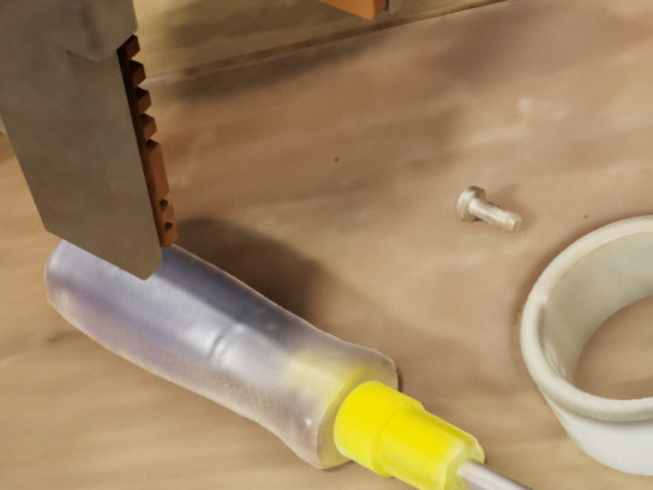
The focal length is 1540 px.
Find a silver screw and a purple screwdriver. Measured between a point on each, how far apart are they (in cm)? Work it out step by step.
Silver screw: pixel (477, 199), depth: about 29.3 cm
Purple screwdriver: pixel (145, 323), depth: about 29.5 cm
Gap across the image: about 6.8 cm
Depth gap = 29.5 - 29.3 = 0.2 cm
Total distance = sqrt(gap across the image^2 + depth gap^2) = sqrt(6.8^2 + 0.2^2) = 6.8 cm
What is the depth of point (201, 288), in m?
0.294
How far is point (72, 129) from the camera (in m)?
0.164
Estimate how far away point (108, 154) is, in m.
0.166
